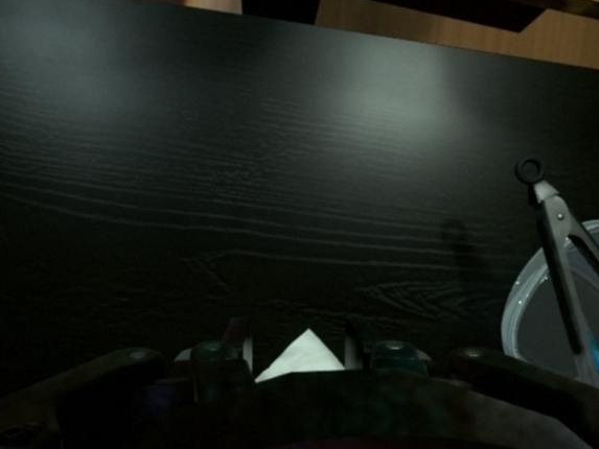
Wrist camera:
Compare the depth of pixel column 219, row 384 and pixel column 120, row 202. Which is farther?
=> Pixel column 120, row 202.
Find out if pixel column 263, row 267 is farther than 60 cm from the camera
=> No.
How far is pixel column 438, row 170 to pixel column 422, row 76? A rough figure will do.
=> 9 cm.
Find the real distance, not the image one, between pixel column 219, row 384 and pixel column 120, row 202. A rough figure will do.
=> 42 cm.
